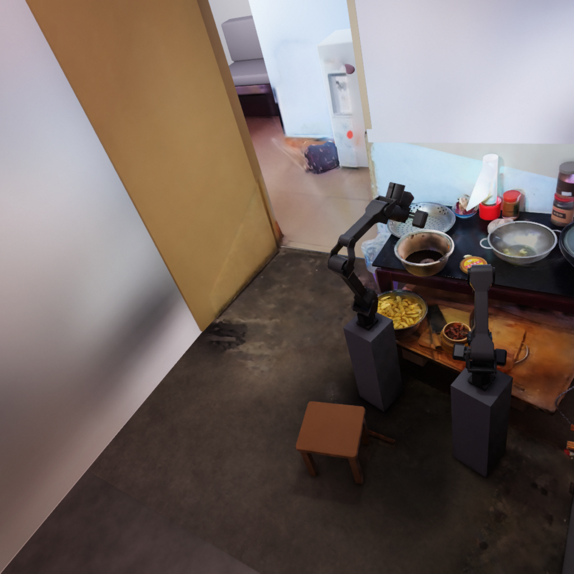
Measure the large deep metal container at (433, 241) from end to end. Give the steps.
Real size ≈ 22.9 cm
Opposite edges: (394, 253), (451, 253)
Size in pixels = 451 − 394 = 57 px
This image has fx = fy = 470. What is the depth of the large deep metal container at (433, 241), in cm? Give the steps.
Distance = focal length × real size ÷ size in pixels = 470 × 22.9 ÷ 57 = 188.8 cm
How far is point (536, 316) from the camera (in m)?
1.97
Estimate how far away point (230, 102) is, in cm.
257.0
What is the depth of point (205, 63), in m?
2.35
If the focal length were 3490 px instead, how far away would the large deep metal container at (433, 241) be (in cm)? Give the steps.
Distance = focal length × real size ÷ size in pixels = 3490 × 22.9 ÷ 57 = 1402.1 cm
